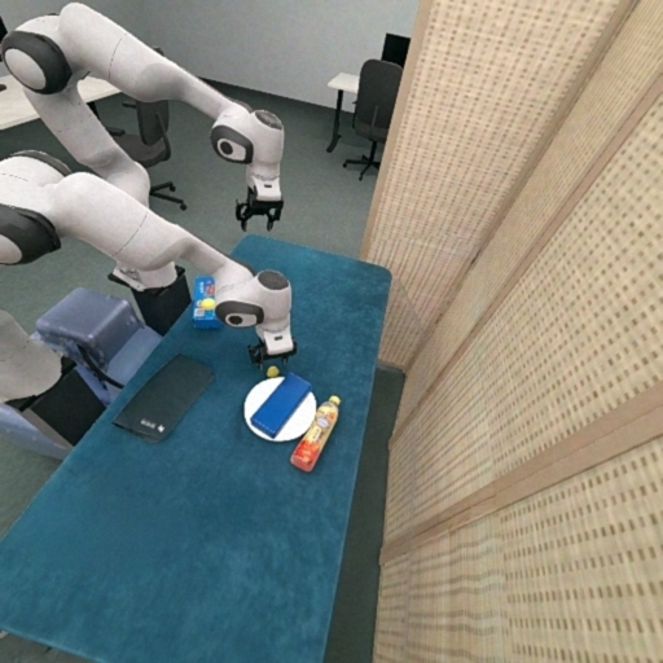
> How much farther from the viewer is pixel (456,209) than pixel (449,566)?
45.2 cm
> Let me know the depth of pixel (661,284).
45.1 cm
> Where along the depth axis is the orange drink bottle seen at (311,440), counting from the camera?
84.1 cm
